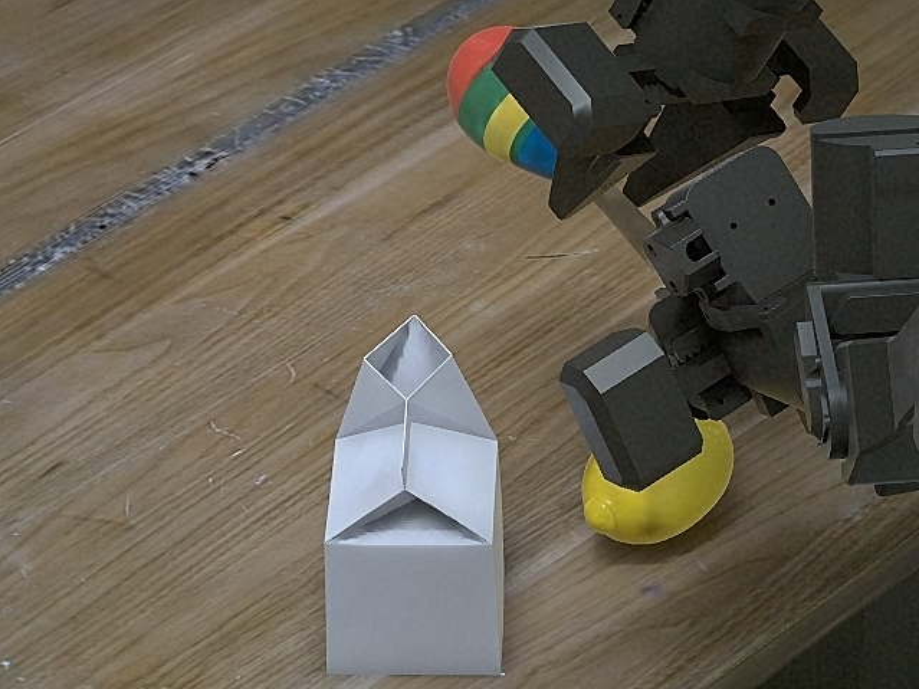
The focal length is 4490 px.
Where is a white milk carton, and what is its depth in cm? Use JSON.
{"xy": [381, 525], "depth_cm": 197.9}
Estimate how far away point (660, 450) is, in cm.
190.3
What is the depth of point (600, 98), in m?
1.905
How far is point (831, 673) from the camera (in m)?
3.235
